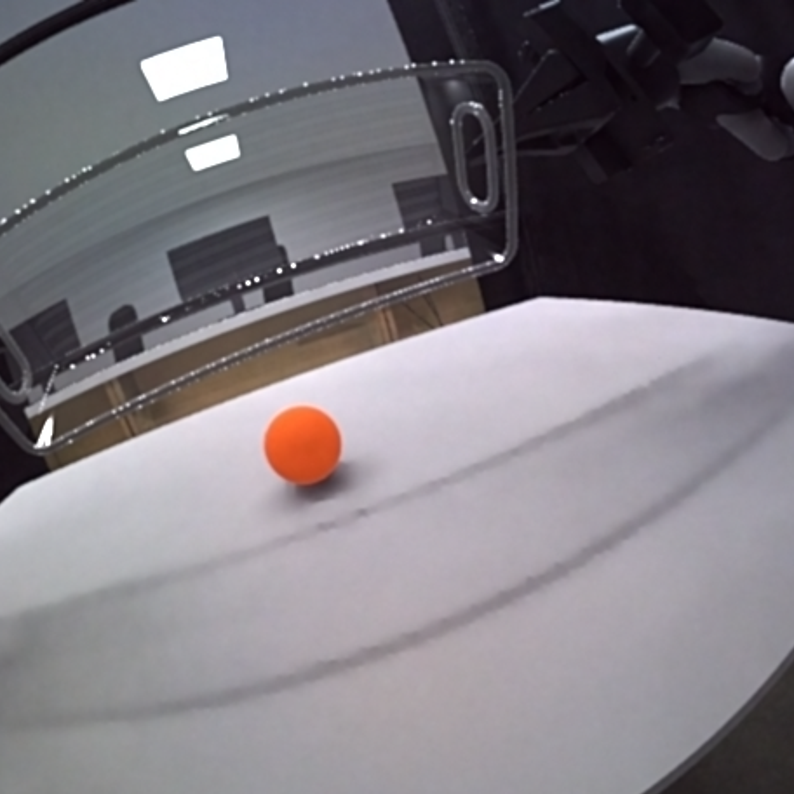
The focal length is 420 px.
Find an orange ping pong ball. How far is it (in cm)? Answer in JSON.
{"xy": [300, 453], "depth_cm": 19.5}
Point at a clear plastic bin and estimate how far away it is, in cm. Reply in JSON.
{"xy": [147, 302], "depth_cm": 20.2}
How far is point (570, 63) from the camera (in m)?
0.143
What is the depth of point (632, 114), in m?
0.158
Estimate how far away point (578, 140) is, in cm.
18.8
